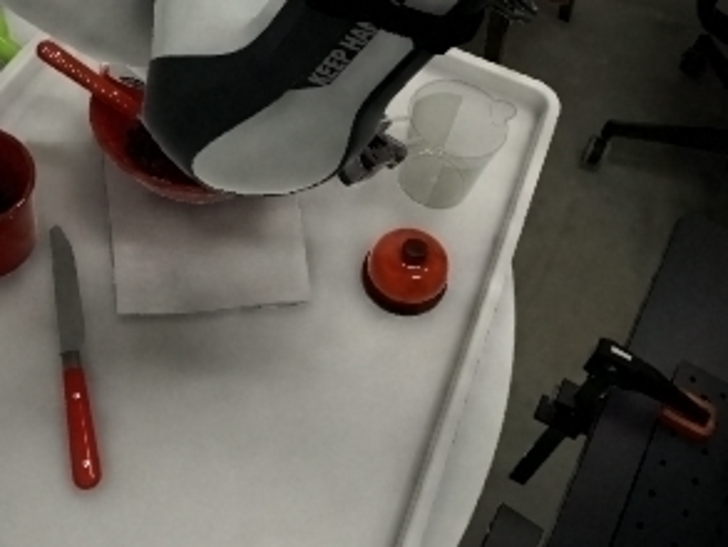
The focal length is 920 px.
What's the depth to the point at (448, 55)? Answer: approx. 87.8 centimetres
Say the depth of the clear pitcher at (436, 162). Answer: approx. 71.0 centimetres
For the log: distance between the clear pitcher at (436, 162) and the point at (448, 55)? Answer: approx. 21.2 centimetres
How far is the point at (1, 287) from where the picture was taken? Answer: approx. 70.8 centimetres
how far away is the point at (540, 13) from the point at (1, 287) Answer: approx. 164.5 centimetres
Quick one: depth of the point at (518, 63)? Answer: approx. 197.7 centimetres
